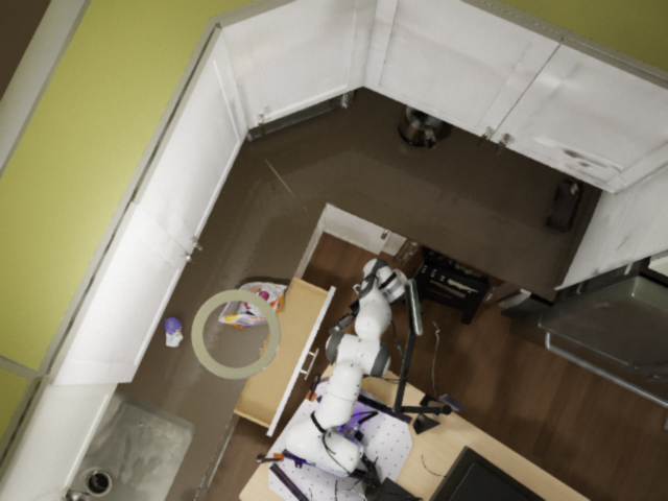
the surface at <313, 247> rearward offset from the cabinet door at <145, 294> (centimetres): 157
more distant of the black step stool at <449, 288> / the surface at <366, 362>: black step stool at <449, 288>
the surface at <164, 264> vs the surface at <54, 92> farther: surface at <164, 264>
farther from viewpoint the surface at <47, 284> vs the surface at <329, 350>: surface at <329, 350>
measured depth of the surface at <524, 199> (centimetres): 357
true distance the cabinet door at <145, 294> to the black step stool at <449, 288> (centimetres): 175
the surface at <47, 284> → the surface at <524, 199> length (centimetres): 201
